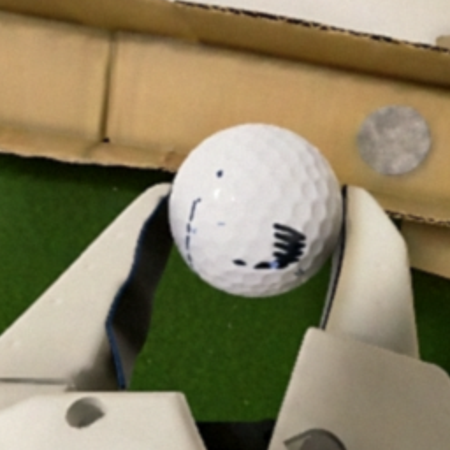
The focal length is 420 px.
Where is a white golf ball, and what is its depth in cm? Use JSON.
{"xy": [232, 231], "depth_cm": 8.5}
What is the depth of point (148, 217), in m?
0.096
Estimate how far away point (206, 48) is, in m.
0.178
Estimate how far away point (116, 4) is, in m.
0.161
